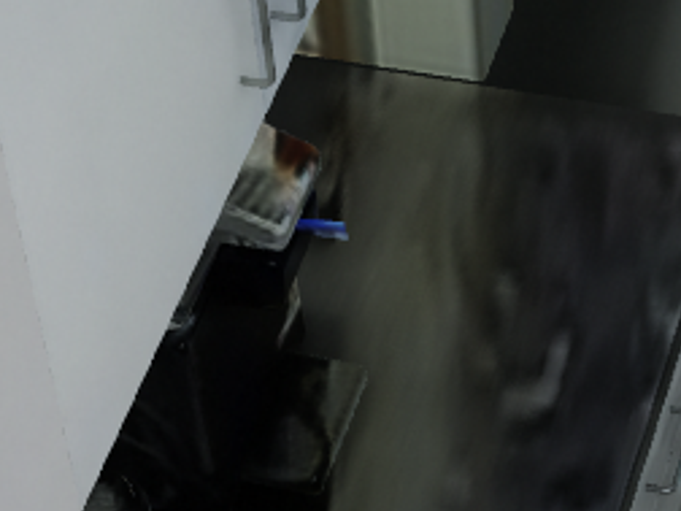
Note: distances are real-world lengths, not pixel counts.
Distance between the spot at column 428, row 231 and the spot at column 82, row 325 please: roughly 0.92 m
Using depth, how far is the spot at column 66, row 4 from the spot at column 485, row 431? roughly 0.95 m
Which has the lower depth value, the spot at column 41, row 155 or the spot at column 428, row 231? the spot at column 41, row 155
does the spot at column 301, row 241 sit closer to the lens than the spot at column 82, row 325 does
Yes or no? no
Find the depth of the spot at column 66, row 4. roughly 2.08 m
